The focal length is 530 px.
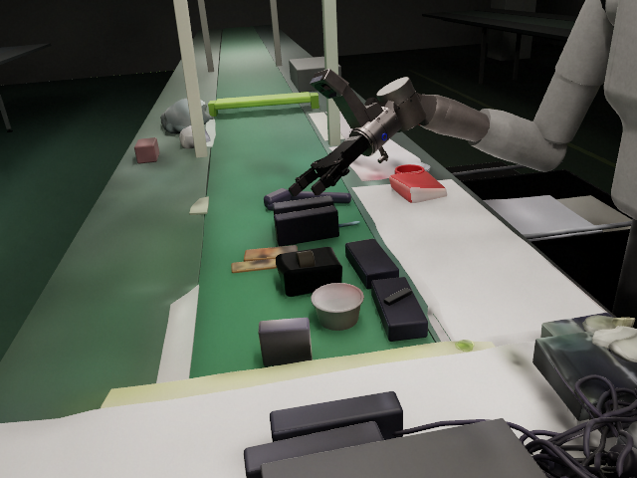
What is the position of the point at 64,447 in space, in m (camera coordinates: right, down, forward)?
(-0.293, 0.240, 0.610)

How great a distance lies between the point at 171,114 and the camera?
6.988 feet

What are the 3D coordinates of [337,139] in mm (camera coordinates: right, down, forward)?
(65, -330, 1766)

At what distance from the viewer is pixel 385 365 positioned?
70.7 cm

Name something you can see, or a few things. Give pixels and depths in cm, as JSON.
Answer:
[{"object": "black tape dispenser", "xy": [295, 280], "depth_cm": 93.2}, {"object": "cup", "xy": [335, 299], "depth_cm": 86.4}]

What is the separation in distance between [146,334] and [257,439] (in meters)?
0.348

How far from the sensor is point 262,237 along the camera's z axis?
1.182 meters

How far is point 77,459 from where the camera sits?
593mm

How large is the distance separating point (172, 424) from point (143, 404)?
0.058 metres

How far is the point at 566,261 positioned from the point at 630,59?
0.608 meters

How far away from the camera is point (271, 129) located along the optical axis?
2025 mm

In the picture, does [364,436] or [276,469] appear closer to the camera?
[276,469]

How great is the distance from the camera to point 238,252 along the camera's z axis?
112.4 cm

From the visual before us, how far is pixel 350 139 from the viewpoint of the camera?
0.940m

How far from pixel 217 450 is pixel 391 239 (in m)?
0.637

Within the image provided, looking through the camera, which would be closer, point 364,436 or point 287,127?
point 364,436

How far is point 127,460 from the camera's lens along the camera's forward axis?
0.589 m

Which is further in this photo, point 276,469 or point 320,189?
point 320,189
